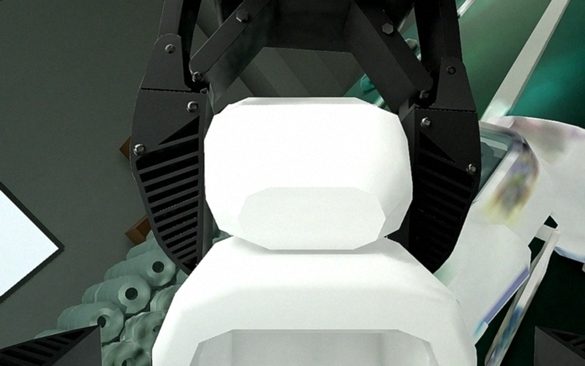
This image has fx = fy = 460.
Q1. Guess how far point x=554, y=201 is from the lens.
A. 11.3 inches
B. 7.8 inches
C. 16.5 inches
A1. A.

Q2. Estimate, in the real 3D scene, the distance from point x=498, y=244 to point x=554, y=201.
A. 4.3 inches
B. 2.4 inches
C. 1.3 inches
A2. B.

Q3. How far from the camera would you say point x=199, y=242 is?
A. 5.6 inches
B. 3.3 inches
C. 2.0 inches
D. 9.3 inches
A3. A.

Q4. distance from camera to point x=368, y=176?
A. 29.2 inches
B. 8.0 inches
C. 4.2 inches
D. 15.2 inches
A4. C.

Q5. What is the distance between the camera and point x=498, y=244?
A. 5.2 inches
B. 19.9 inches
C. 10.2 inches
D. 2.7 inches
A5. C.

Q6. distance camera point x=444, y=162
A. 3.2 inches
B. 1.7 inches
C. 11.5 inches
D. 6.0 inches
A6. D.

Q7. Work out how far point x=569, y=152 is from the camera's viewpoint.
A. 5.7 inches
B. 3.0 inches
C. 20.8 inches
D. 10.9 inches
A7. D.

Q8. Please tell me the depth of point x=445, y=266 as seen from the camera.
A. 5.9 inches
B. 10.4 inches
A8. B.

